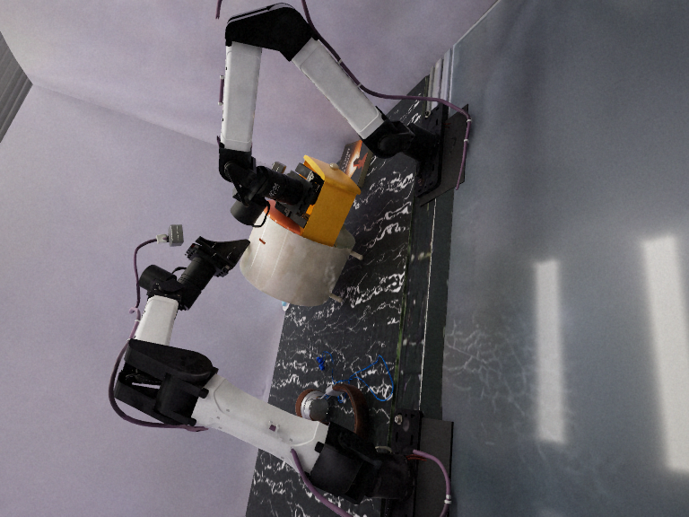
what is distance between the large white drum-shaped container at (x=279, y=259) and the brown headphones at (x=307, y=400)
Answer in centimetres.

31.5 cm

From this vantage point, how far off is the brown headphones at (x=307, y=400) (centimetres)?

90.3 cm

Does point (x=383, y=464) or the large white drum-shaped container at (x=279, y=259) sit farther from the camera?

the large white drum-shaped container at (x=279, y=259)

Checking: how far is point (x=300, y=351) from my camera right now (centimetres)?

119.7 cm

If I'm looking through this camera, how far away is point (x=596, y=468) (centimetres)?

41.0 cm

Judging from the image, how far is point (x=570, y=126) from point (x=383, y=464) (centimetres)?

54.6 cm

